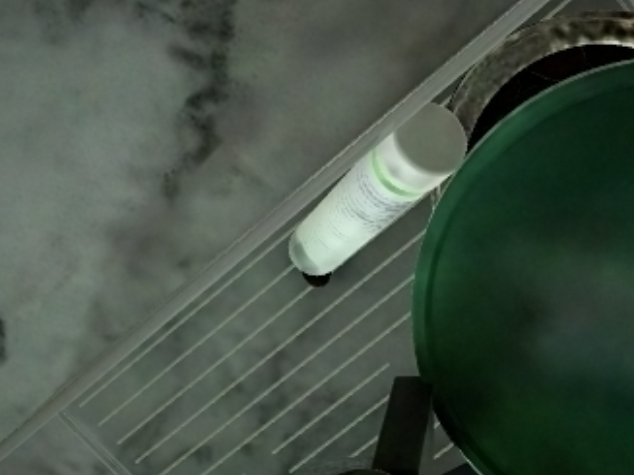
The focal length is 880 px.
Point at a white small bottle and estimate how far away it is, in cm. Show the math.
Pixel: (348, 231)
Edges: (329, 192), (369, 240)
Apparent size = sqrt((369 - 329)**2 + (240 - 192)**2) = 62 px
Real size ~ 1.8 cm
Distance = focal length * real size / apparent size = 880 * 1.8 / 62 = 25.5 cm
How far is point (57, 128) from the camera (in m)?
0.295
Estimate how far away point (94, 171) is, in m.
0.299
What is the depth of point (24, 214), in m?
0.303
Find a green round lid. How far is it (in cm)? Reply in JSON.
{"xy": [627, 218], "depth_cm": 14.4}
